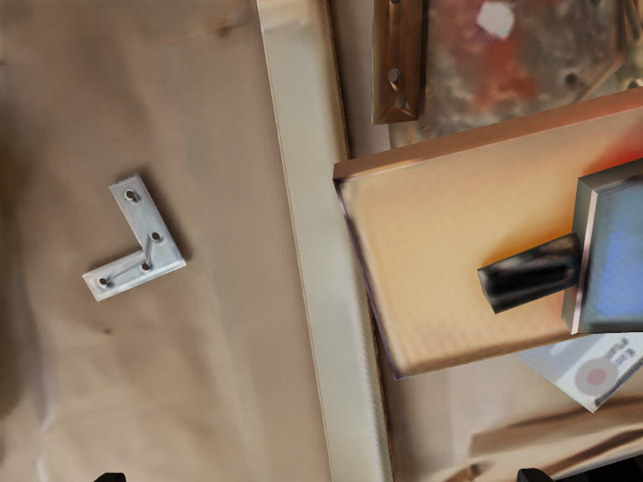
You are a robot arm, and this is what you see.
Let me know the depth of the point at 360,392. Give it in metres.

Approx. 0.28 meters.

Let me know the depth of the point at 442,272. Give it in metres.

Approx. 0.15 meters.

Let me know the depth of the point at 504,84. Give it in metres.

Approx. 0.21 meters.

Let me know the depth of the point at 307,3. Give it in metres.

Approx. 0.24 meters.

